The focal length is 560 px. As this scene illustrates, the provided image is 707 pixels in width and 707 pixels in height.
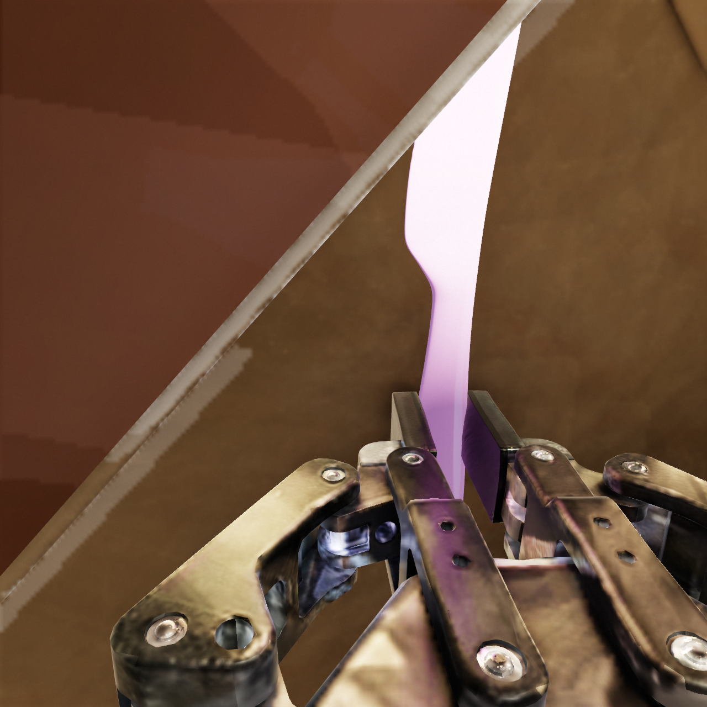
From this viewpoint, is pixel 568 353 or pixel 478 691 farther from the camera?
pixel 568 353

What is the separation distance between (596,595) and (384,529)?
0.050 meters

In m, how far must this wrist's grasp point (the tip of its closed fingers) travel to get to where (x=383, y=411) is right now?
0.020

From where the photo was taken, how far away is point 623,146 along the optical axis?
0.159 metres

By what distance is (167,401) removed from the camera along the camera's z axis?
0.061 metres

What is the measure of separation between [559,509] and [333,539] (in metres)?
0.048

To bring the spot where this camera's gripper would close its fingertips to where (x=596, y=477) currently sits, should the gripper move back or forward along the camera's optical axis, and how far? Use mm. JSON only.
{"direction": "back", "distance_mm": 43}

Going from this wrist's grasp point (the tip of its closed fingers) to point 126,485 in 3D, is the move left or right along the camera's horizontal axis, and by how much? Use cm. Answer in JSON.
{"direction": "left", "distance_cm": 9.6}

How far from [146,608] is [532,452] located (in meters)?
0.087

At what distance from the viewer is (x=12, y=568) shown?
2.63 inches

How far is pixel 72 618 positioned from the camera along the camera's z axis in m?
0.195

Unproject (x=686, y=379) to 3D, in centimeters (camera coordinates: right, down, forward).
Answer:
(12.7, 1.0, 21.5)

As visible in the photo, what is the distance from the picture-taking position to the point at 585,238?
0.171m

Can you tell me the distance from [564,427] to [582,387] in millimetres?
18

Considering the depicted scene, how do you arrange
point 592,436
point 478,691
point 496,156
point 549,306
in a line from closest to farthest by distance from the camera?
point 478,691 < point 496,156 < point 549,306 < point 592,436

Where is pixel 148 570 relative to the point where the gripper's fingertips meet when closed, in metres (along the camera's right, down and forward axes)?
(-0.096, 0.053, 0.020)

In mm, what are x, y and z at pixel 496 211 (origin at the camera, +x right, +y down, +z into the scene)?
(40, -40, 159)

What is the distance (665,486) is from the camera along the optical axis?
0.380 ft

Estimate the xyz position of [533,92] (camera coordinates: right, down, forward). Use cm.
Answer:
(4.6, -6.7, 14.5)

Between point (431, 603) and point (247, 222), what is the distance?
0.072 metres

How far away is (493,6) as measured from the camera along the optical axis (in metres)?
0.027

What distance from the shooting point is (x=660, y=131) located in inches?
6.28

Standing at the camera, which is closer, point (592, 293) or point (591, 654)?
point (591, 654)

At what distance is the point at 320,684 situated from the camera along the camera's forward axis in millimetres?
255

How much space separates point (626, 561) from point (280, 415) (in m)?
0.108

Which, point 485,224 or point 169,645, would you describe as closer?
point 169,645

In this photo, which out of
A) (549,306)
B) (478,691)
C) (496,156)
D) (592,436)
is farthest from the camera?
(592,436)
